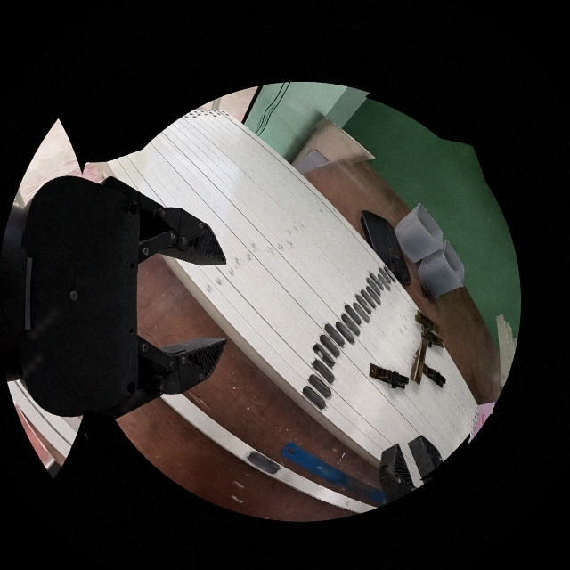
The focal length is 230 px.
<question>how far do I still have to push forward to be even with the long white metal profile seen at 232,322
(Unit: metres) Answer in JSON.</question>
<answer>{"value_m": 0.076}</answer>
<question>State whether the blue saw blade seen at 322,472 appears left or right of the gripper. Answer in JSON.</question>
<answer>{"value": "right"}</answer>
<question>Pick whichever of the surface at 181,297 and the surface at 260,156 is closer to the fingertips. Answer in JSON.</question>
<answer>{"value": "surface at 181,297"}</answer>
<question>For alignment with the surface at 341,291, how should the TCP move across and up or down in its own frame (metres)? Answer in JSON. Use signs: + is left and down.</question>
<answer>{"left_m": -0.120, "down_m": -0.017}</answer>
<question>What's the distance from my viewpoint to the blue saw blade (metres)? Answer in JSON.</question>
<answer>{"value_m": 0.266}</answer>
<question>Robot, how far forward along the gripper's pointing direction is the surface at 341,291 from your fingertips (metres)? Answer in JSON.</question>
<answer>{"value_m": 0.208}</answer>
